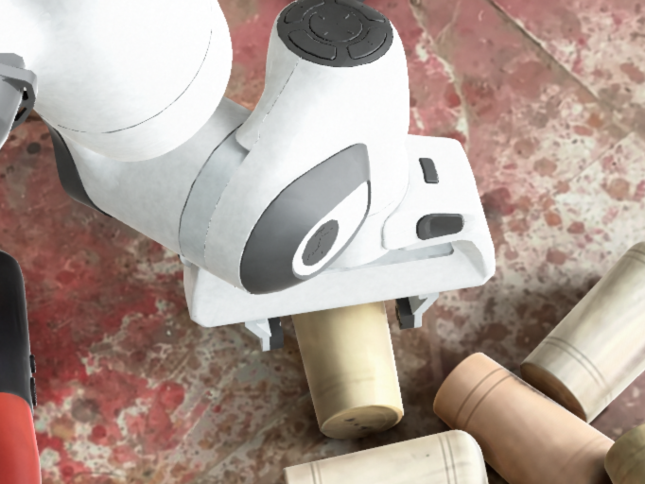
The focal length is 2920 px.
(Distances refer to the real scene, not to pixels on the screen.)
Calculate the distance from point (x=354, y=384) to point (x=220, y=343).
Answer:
0.12 metres
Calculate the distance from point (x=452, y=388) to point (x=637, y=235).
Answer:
0.20 metres
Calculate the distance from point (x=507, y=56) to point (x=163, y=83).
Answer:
0.67 metres
